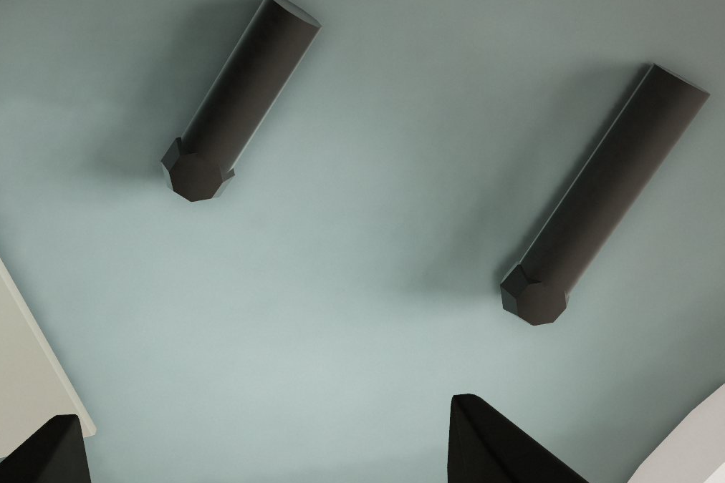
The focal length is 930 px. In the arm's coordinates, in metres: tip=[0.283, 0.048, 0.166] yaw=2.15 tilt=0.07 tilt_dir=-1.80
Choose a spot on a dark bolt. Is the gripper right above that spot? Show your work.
Dark bolt: pixel (251, 59)
Going straight down, the gripper lands at: (286, 86)
Error right in the image ~ -0.008 m
Error up in the image ~ 0.012 m
Image right, in the arm's axes = (cos(yaw), sin(yaw)) = (cos(2.15), sin(2.15)) = (-0.547, 0.837)
Image up, in the arm's axes = (-sin(yaw), cos(yaw)) = (-0.837, -0.547)
Move = error right * image right + error up * image up = -0.008 * (-0.547, 0.837) + 0.012 * (-0.837, -0.547) = (-0.006, -0.013) m
New position = tip + move = (0.283, 0.048) + (-0.006, -0.013) = (0.277, 0.035) m
Distance to move = sqrt((-0.006)**2 + (-0.013)**2) = 0.014 m
Lined up (within 0.02 m)? 0.014 < 0.02, so yes
